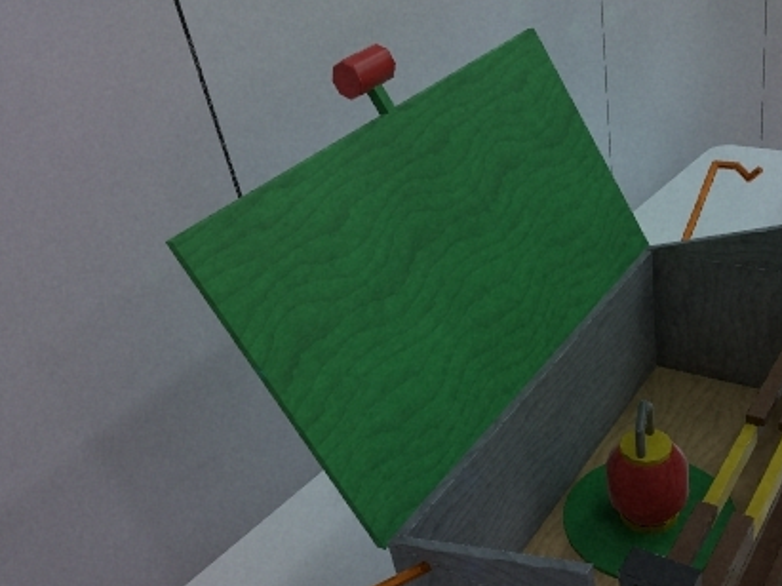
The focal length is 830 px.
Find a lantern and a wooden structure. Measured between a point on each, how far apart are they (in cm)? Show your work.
Lantern: pixel (649, 501), depth: about 32.6 cm
Wooden structure: pixel (446, 292), depth: about 31.2 cm
Gap across the image: about 11.5 cm
Depth gap = 32.6 - 31.2 = 1.4 cm
Total distance = sqrt(gap across the image^2 + depth gap^2) = sqrt(11.5^2 + 1.4^2) = 11.6 cm
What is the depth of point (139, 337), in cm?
45.3
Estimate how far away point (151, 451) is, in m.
0.477
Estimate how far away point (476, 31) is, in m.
0.598
